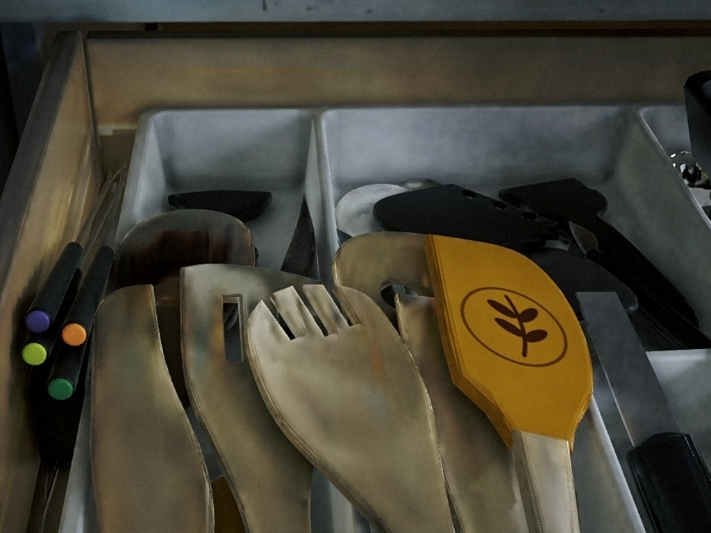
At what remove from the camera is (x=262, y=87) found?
1.943 feet

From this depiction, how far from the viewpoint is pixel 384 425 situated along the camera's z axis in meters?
0.368

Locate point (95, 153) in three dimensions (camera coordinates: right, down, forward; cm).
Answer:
(-15.2, -6.6, 61.6)

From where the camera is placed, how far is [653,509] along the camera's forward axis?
14.85 inches

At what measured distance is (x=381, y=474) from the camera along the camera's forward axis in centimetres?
35.4

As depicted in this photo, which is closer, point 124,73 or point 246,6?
point 246,6

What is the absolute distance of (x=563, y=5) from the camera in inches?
20.77

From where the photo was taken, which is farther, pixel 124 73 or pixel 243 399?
pixel 124 73

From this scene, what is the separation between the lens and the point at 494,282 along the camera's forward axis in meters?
0.429

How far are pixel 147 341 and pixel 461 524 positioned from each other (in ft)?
0.440

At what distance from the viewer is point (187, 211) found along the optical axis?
0.490 m

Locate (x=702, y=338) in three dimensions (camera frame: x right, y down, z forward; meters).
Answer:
(0.157, 0.032, 0.475)

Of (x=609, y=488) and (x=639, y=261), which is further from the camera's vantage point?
(x=639, y=261)

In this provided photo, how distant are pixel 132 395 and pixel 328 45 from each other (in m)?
0.272

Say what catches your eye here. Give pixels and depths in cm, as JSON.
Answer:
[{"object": "wooden turner", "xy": [167, 458], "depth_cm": 36.1}, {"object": "wooden utensil", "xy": [375, 463], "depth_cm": 35.7}, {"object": "yellow spatula", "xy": [504, 339], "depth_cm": 40.3}, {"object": "fondue fork", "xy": [85, 314], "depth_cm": 39.6}]

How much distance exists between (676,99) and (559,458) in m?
0.328

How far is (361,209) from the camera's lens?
0.587 meters

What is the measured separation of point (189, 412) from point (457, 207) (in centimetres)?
22.2
